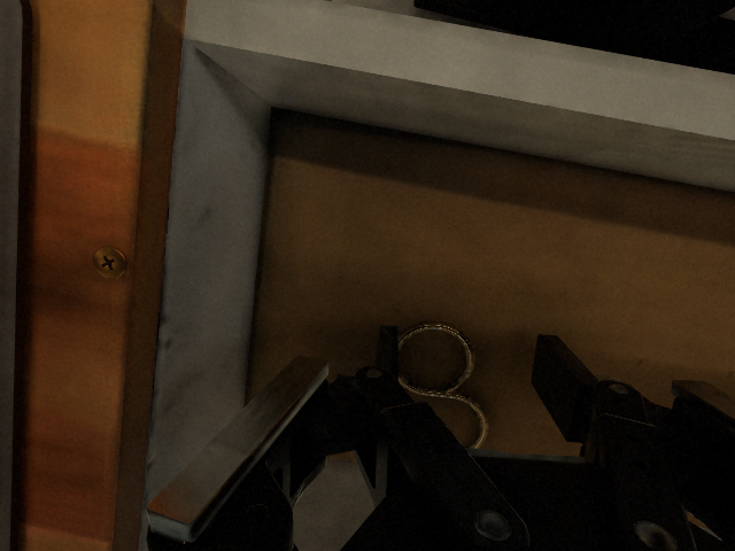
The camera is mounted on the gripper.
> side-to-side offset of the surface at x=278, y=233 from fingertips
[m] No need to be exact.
left 0.07
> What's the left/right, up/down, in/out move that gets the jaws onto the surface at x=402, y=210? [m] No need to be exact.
left 0.03 / up 0.05 / forward 0.01
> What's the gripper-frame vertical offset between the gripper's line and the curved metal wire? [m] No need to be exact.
down 0.04
